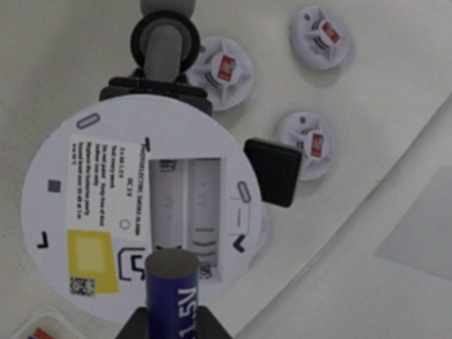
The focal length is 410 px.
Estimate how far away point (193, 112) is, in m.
0.142
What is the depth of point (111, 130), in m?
0.143
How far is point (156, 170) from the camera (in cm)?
16.5
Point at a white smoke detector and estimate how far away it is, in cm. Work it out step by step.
Pixel: (112, 198)
Edge pixels: (22, 230), (256, 181)
Size in the image = √((256 − 22)² + (230 − 181)²) = 239 px
True size ≈ 9.4 cm
Distance = focal length × true size ÷ size in the image = 410 × 9.4 ÷ 239 = 16.1 cm
